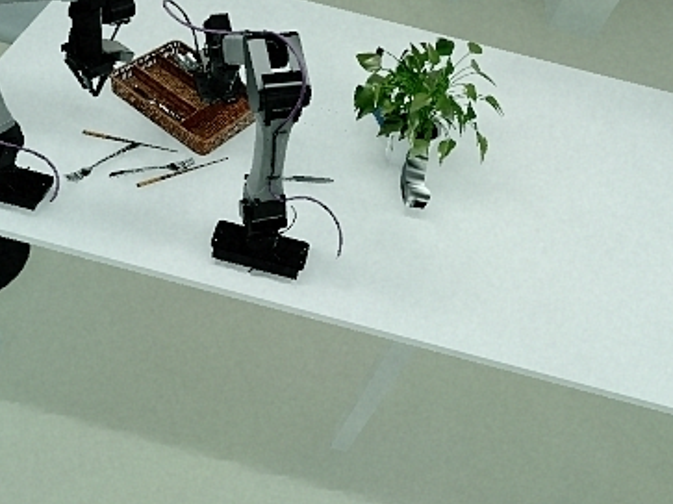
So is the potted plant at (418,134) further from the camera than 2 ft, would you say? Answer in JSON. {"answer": true}
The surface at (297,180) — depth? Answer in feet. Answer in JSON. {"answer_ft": 4.7}
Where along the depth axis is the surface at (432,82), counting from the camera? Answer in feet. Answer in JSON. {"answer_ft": 4.4}
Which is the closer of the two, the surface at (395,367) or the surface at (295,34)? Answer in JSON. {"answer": "surface at (295,34)"}
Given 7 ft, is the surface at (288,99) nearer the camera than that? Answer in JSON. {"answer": true}
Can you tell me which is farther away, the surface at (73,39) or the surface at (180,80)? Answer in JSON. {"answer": "surface at (180,80)"}
